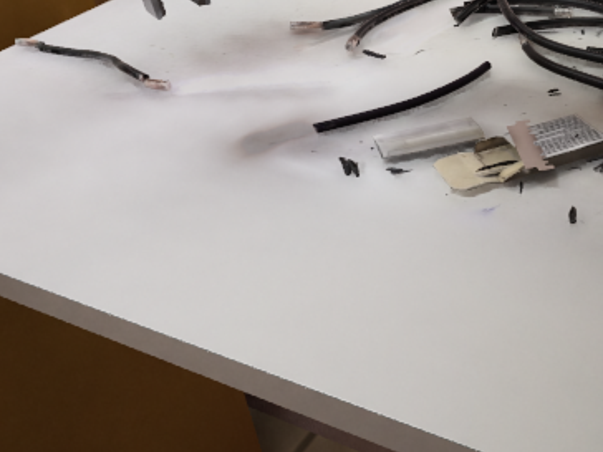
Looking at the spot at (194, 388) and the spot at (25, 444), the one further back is the spot at (194, 388).
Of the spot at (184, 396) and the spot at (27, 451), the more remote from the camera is the spot at (184, 396).
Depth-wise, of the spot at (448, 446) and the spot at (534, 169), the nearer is the spot at (448, 446).
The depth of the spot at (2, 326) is 757mm.
